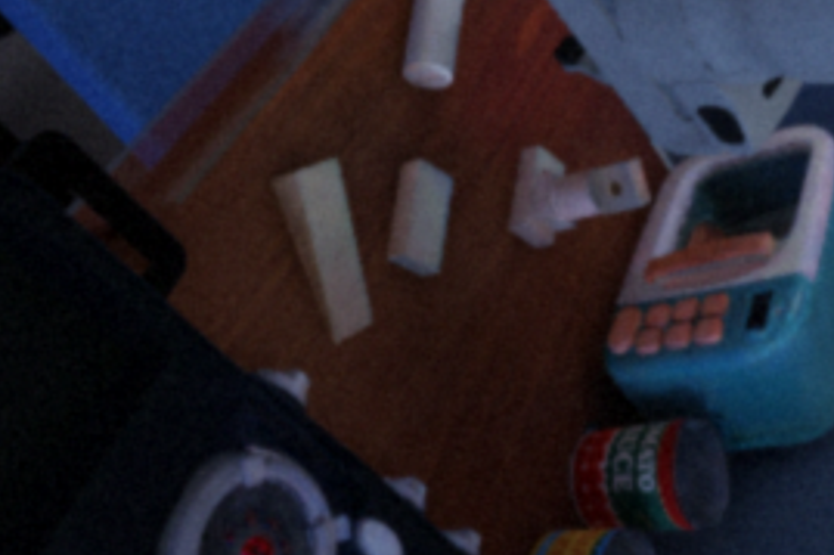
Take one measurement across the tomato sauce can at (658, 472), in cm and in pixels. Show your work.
Real size ≈ 10.3 cm
Edges: (570, 472), (728, 472)
Size in pixels = 728 − 570 = 158 px
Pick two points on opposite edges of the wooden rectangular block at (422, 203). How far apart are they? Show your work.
Real size ≈ 6.3 cm
Edges: (412, 269), (429, 164)
Size in pixels = √((429 − 412)² + (269 − 164)²) = 106 px
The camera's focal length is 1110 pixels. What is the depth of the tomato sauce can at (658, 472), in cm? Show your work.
Distance from the camera = focal length × real size ÷ size in pixels = 1110 × 10.3 ÷ 158 = 72.4 cm
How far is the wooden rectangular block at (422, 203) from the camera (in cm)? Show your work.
Distance from the camera = focal length × real size ÷ size in pixels = 1110 × 6.3 ÷ 106 = 66.0 cm
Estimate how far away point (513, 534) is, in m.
0.658
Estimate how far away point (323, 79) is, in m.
0.611
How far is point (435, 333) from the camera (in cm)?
64.1
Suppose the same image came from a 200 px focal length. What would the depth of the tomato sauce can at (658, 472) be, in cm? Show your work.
Distance from the camera = focal length × real size ÷ size in pixels = 200 × 10.3 ÷ 158 = 13.0 cm
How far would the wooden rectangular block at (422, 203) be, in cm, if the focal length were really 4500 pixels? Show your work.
Distance from the camera = focal length × real size ÷ size in pixels = 4500 × 6.3 ÷ 106 = 267.5 cm
